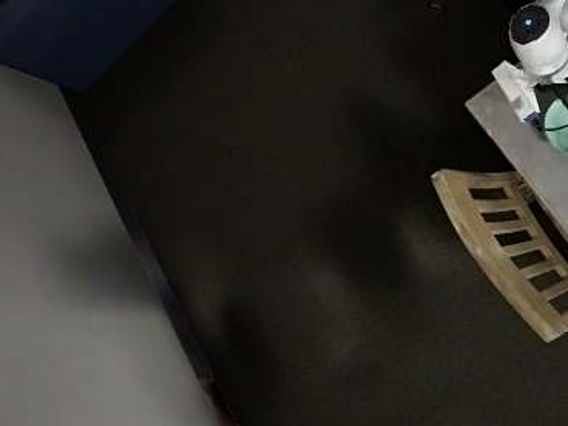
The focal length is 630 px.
The direct distance between the chair located at (466, 226) and the point at (184, 272) works out to 5.5 feet.
Straight-line distance, the point at (340, 422) to the point at (14, 422): 3.8 feet.
As for the point at (351, 101) and the chair located at (466, 226), the farther away is the point at (351, 101).
The estimated depth of the point at (14, 422) from the camera is 5.9 feet.
In this image, the depth of the point at (93, 372) is roughly 7.1 feet.
Of the point at (340, 422) and the point at (184, 272), the more distant from the viewpoint is the point at (184, 272).
